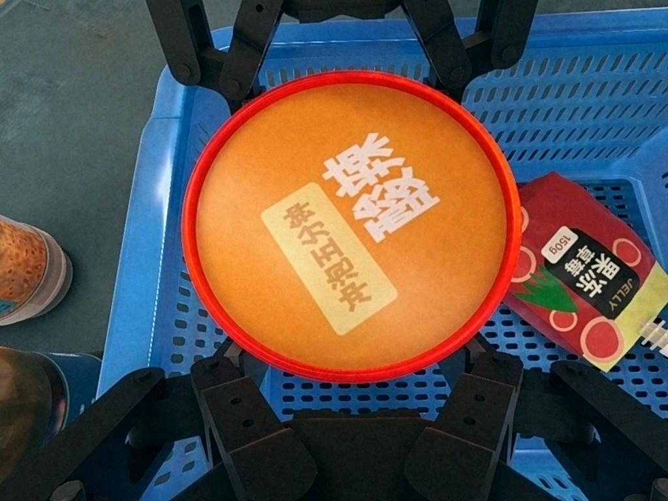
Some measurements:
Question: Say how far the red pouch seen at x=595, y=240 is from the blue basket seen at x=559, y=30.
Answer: The distance is about 12.0 cm.

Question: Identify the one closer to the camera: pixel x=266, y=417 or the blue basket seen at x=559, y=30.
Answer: That would be pixel x=266, y=417.

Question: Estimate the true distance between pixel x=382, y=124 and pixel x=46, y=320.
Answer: I'd say 27.2 cm.

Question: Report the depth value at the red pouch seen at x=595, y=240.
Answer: Roughly 21.1 cm from the viewpoint.

